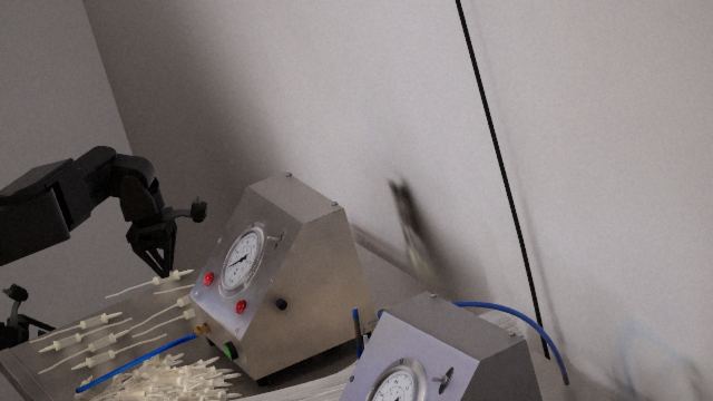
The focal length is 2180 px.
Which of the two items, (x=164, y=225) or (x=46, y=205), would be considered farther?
(x=164, y=225)

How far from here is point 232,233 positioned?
348.2 centimetres

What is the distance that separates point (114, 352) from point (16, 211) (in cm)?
32.9

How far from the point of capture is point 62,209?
3.50 m

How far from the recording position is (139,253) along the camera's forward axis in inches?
145.81

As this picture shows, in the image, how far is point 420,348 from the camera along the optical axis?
2781 mm

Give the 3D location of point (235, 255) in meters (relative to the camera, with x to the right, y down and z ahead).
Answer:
(-0.190, 0.087, 3.425)

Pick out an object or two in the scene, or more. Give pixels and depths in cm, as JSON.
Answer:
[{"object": "blue air hose", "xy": [110, 375], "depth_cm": 340.0}, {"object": "steel air tester", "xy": [309, 263], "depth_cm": 329.8}]

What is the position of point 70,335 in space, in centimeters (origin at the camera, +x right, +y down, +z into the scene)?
(-49.0, 23.2, 374.5)

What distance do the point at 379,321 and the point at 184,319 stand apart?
851 mm

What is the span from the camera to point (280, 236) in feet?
10.89

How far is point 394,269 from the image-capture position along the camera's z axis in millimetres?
3627

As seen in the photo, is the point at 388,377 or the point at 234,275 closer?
the point at 388,377

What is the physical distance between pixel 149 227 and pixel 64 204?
229mm

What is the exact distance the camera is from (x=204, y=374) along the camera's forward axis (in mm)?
3352

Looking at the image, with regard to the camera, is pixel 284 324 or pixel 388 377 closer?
pixel 388 377

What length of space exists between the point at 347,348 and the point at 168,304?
489mm

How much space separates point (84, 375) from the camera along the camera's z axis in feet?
11.69
